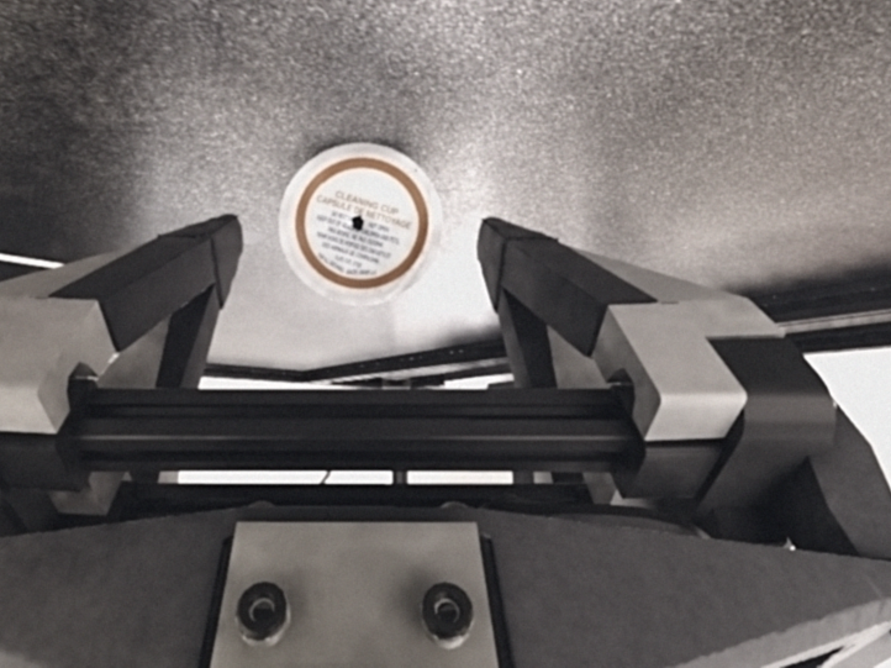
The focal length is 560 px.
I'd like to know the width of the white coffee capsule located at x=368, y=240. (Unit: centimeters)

5.1 centimeters

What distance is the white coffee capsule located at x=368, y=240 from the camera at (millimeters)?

173 millimeters

